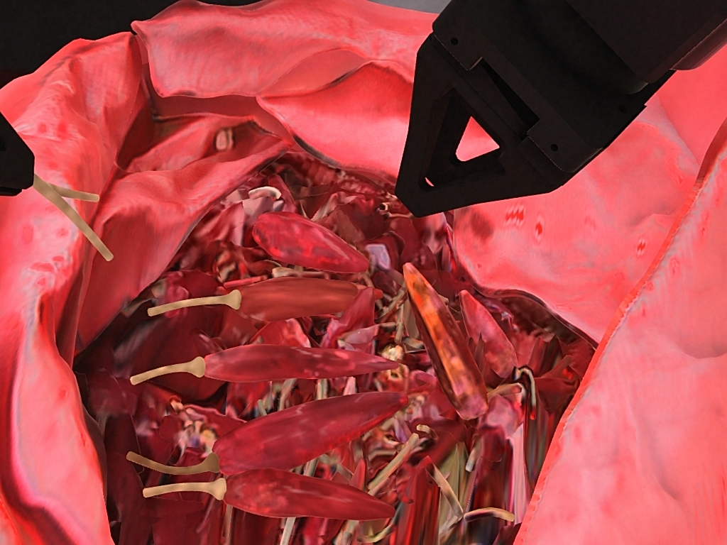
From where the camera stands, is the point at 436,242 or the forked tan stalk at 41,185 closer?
the forked tan stalk at 41,185
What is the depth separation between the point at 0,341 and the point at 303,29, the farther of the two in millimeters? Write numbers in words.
one hundred twenty-eight millimetres
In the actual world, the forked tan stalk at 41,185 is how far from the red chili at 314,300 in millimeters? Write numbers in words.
two hundred six millimetres
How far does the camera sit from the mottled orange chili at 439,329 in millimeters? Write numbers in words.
five hundred thirty millimetres
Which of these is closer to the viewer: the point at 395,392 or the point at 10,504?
the point at 10,504
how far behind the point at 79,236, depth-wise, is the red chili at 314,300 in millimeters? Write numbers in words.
eighty-two millimetres
